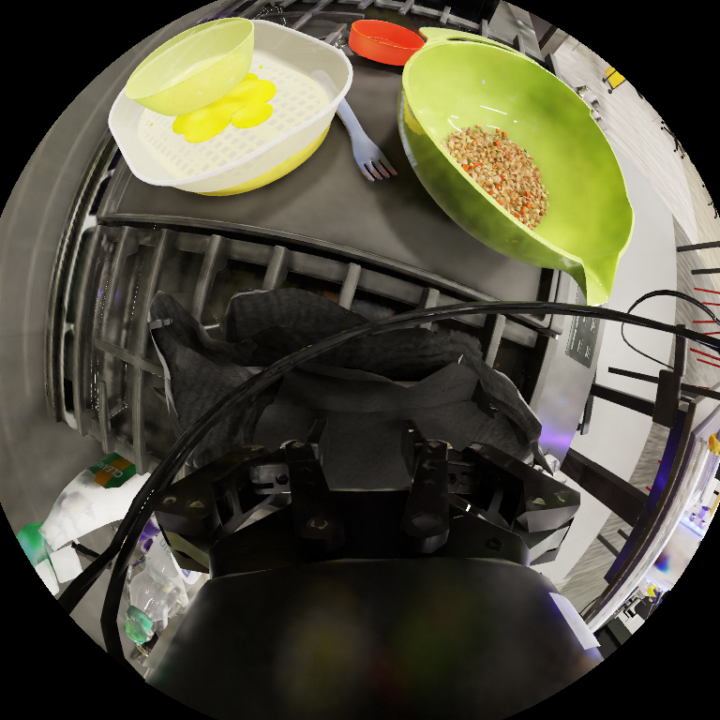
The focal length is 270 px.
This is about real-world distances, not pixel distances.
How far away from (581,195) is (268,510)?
1.351 feet

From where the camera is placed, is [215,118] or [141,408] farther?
[141,408]

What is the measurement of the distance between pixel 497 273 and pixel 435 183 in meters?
0.105

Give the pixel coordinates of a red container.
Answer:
(396,61)

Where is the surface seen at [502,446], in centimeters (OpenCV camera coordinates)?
(11.7, 7.1, 19.0)

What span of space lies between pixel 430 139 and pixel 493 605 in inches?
5.79

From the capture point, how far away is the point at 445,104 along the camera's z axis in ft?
0.453

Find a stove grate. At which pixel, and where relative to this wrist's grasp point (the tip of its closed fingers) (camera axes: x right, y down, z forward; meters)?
(311,265), offset (-0.040, -0.117, 0.035)

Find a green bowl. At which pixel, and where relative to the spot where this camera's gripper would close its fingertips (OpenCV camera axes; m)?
(591, 192), offset (0.195, -0.188, -0.024)

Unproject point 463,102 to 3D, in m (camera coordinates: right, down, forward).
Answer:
(0.088, -0.218, 0.138)

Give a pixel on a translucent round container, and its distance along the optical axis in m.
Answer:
(218,94), 0.115 m

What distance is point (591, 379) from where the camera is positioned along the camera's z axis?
25.1 cm

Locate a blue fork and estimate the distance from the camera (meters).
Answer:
[362, 145], 0.167 meters

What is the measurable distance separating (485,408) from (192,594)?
2.612 ft

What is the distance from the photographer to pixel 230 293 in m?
0.243

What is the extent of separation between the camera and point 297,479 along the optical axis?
0.247 feet

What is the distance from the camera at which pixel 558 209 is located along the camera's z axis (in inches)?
6.34

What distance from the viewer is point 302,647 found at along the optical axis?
0.042ft

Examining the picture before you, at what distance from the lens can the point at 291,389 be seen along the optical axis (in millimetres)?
149

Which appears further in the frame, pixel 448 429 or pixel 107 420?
pixel 107 420

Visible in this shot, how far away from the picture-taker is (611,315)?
71 mm

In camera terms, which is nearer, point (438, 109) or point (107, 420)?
point (438, 109)
